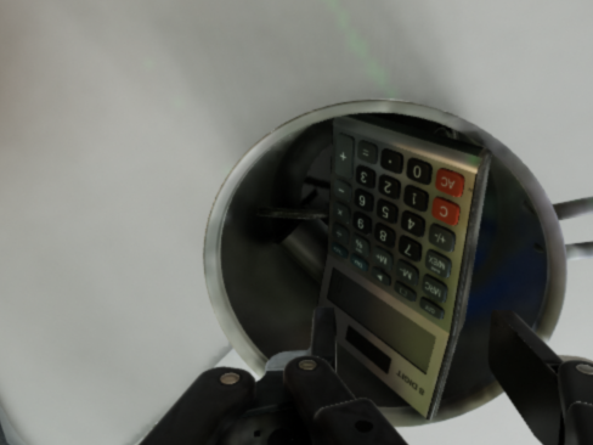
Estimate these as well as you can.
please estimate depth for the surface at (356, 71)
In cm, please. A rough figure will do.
about 29 centimetres
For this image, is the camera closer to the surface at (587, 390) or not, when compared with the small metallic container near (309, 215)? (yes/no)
yes
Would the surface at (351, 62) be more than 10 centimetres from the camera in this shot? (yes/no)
yes
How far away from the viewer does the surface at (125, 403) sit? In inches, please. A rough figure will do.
about 17 inches
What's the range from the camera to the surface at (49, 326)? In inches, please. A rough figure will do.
about 17 inches
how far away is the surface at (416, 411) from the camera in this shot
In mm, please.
about 251 millimetres
